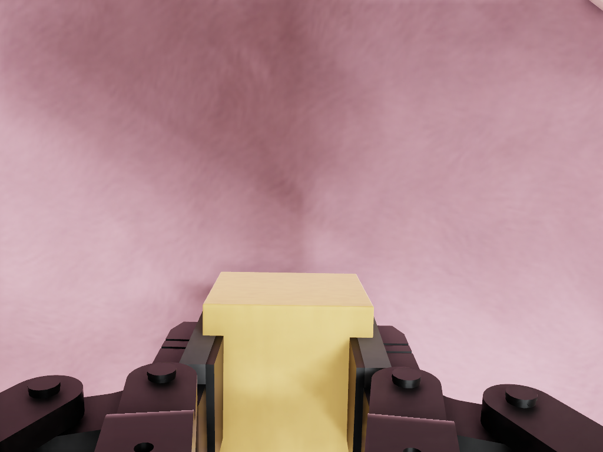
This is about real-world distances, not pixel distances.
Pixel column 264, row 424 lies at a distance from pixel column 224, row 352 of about 2 cm.
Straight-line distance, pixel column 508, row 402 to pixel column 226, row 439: 6 cm.
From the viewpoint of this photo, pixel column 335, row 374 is 13 cm away.
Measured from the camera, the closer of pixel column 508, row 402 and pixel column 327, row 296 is pixel column 508, row 402.
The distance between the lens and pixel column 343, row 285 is 15 cm.
